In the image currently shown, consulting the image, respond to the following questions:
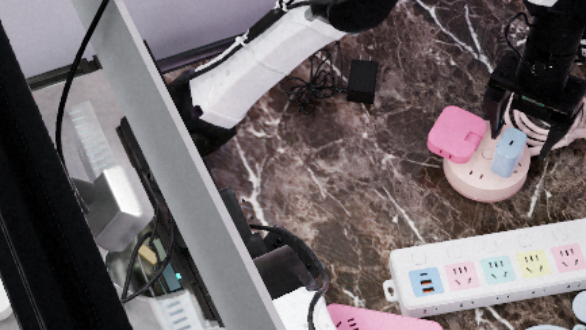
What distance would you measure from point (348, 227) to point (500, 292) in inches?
7.69

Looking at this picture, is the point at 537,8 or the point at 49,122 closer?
the point at 537,8

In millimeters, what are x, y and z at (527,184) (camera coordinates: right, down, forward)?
(281, 24, 1685)

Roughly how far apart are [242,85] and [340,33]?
128mm

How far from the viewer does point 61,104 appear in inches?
31.01

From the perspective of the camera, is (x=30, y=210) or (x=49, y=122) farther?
(x=49, y=122)

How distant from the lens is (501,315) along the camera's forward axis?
62.37 inches

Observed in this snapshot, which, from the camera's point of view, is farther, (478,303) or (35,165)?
(478,303)

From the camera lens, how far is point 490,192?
165.0 cm

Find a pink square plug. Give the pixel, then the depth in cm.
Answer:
[458, 126], 167.2 cm

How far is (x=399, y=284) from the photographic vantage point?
5.149 feet

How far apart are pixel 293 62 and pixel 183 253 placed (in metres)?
0.286

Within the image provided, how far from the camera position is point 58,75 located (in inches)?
69.21

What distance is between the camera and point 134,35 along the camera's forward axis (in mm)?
801

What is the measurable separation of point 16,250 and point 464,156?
115.5 cm

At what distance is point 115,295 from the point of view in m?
0.528

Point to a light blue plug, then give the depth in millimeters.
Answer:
(505, 164), 1632 millimeters

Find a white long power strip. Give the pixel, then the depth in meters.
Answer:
(493,272), 1.579 meters

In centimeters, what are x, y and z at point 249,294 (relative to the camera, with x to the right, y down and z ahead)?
(-2.2, 6.5, 70.7)

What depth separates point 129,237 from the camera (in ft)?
2.858
